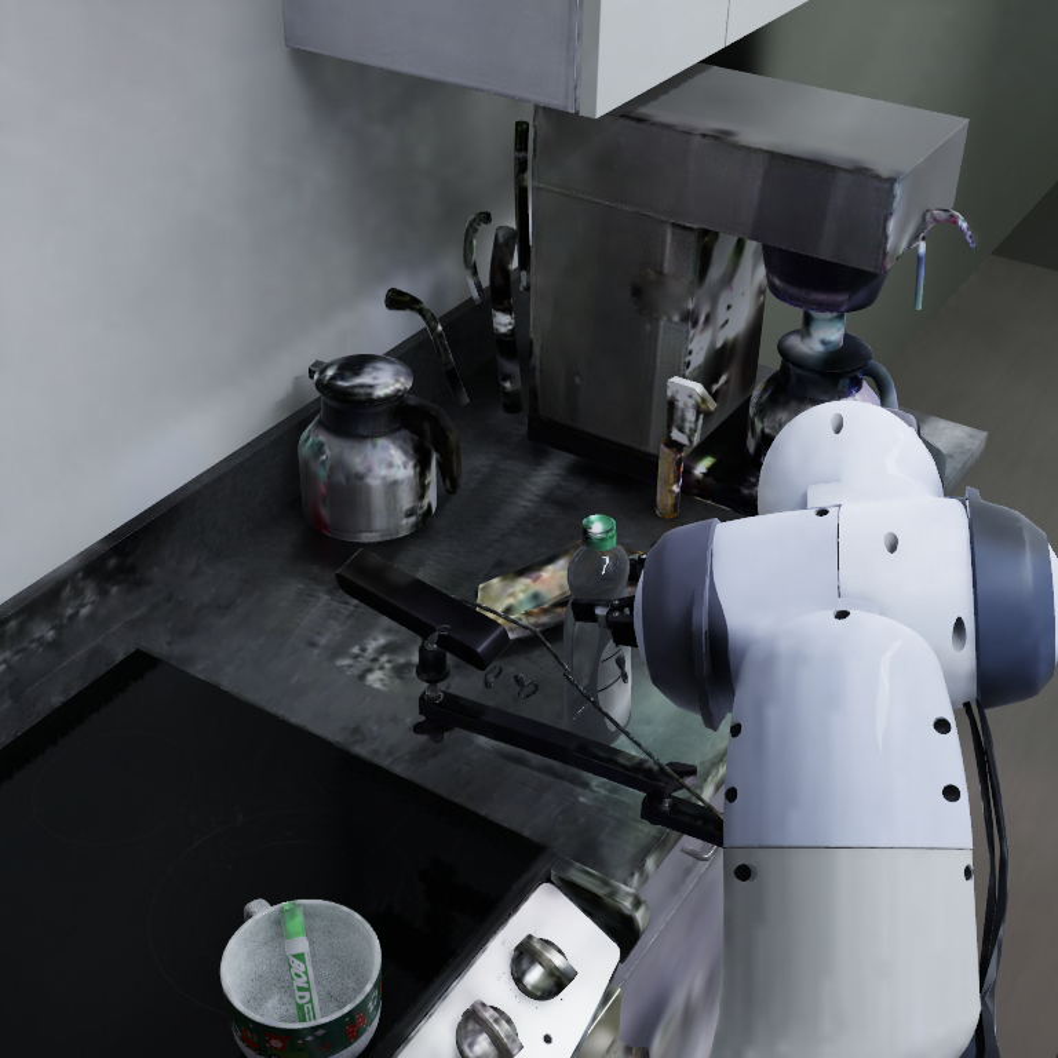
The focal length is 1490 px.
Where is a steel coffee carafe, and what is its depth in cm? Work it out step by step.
Location: (378, 492)
Edge pixels: (371, 354), (386, 539)
Span in the image = √((386 − 371)² + (539 − 354)²) = 186 px
Actual span ≈ 21.7 cm
Distance from the camera = focal length × actual span / span in the image = 1490 × 21.7 / 186 = 173.8 cm
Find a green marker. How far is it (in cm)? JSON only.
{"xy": [301, 985], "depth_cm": 115.2}
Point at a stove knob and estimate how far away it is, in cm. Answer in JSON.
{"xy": [478, 1040], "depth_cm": 118.7}
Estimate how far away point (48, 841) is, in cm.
135.4
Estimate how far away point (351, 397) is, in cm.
167.5
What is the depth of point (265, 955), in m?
1.196
